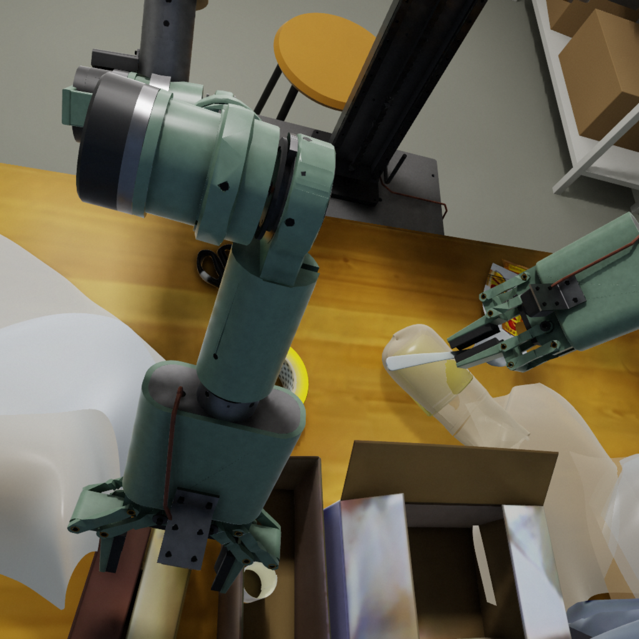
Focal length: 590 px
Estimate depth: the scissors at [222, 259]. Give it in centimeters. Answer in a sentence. From the lens, the scissors at [222, 259] is about 77.6 cm away.
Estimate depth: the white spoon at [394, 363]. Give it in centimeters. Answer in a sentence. From the lens, the white spoon at [394, 363] is about 60.4 cm away.
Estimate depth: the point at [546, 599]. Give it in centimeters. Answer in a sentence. From the lens, the point at [546, 599] is about 54.8 cm away.
